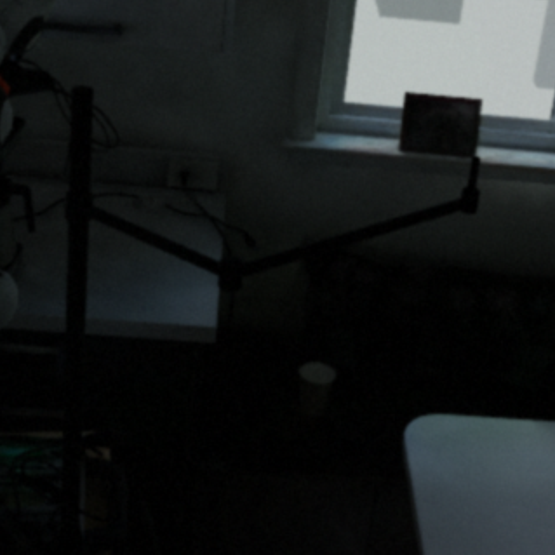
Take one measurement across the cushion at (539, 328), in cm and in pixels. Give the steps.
Physical span ≈ 30.6 cm
Edges: (535, 396), (543, 277)
Span in the image = √((543 - 535)² + (396 - 277)²) = 119 px
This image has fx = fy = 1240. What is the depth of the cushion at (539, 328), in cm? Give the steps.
Depth = focal length × physical span / span in the image = 1240 × 30.6 / 119 = 318.9 cm
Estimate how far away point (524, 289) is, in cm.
315.8
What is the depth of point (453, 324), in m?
3.09
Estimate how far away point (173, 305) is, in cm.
261.3
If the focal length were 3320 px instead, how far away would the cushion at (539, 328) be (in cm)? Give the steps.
Depth = focal length × physical span / span in the image = 3320 × 30.6 / 119 = 853.7 cm
